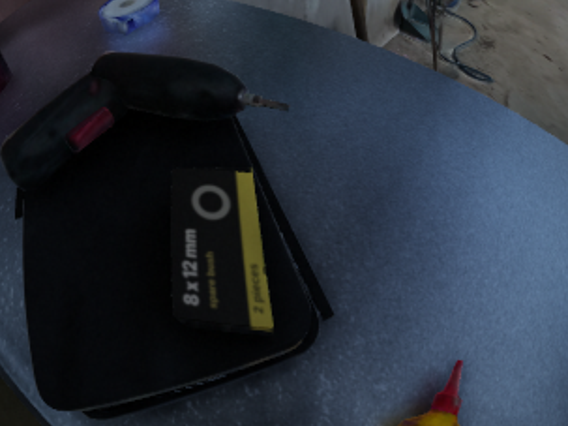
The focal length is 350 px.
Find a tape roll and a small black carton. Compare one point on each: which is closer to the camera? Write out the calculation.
Tape roll: pixel (145, 6), depth: about 40.9 cm
Small black carton: pixel (212, 224), depth: about 17.4 cm
Comparison: 17.4 < 40.9
Closer to the camera: small black carton
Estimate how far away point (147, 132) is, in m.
0.24
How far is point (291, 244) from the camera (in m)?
0.24
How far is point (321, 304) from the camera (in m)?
0.22
